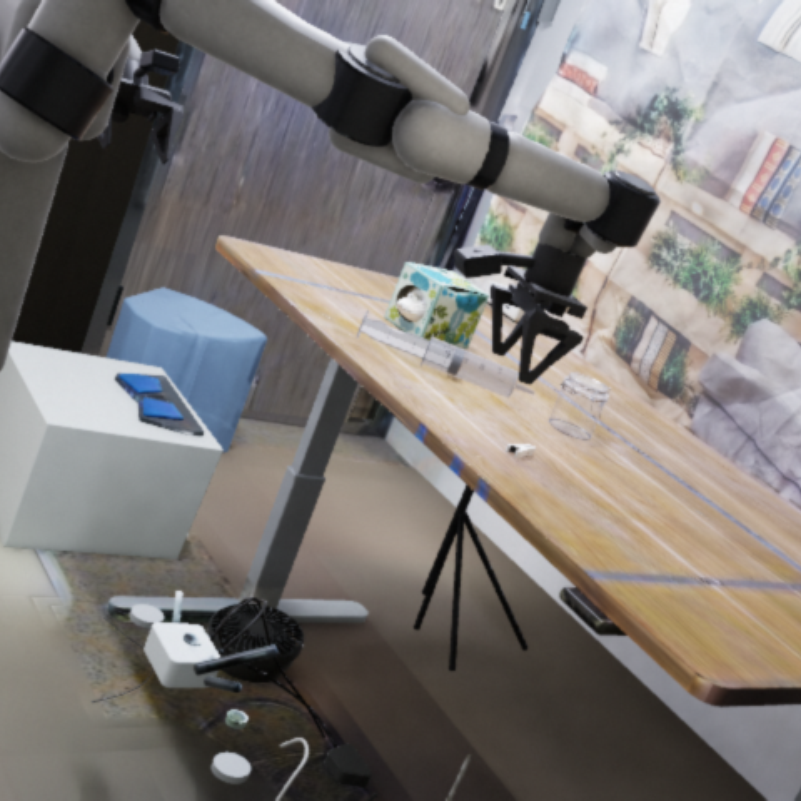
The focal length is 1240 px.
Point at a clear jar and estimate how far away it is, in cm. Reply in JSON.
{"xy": [578, 413], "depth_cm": 201.8}
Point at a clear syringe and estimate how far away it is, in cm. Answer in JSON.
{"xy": [484, 377], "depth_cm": 207.7}
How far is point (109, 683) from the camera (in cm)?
243.5
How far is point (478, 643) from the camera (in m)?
3.20
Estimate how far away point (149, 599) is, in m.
2.72
